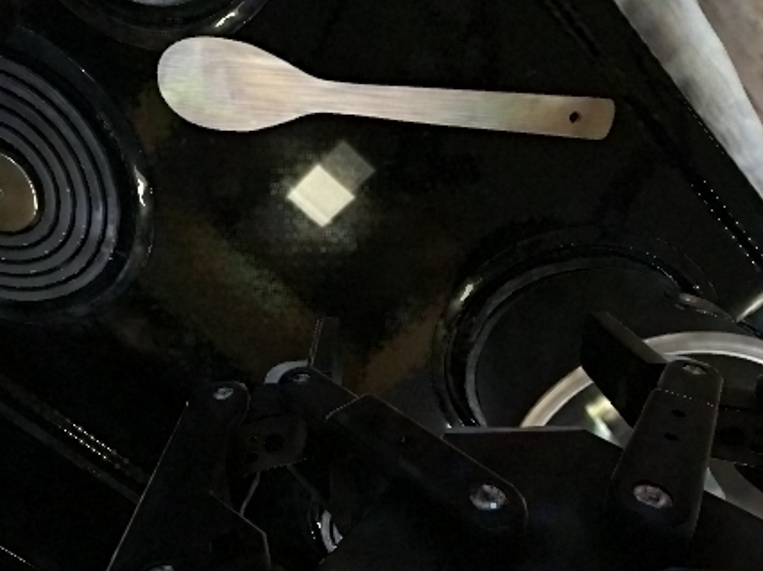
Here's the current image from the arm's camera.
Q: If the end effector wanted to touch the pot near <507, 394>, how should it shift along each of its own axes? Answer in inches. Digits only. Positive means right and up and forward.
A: +2.1, -3.3, +3.1
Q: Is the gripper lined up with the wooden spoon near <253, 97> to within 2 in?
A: No
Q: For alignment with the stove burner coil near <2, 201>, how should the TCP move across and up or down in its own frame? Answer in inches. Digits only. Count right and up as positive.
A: -12.2, +0.7
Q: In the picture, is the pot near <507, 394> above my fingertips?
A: No
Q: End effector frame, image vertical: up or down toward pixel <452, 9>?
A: up
